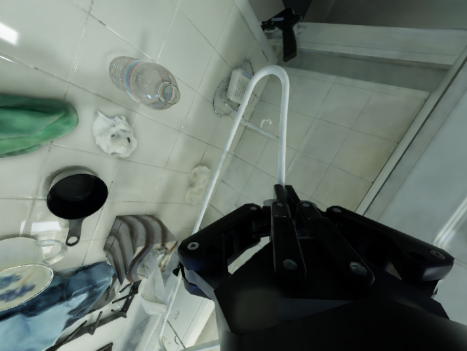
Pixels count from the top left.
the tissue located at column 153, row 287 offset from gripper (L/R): Left by 244mm
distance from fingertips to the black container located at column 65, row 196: 446mm
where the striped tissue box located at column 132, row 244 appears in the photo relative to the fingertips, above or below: Below
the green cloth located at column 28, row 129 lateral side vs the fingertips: Left
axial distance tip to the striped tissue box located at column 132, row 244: 169mm
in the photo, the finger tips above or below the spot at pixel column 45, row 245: Above
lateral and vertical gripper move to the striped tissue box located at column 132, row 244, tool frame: Left by 304mm, then down by 212mm
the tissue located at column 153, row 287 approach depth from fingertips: 119mm
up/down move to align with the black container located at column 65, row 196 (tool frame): Down by 88mm
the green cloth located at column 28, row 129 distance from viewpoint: 265mm
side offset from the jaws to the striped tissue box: Left by 304mm
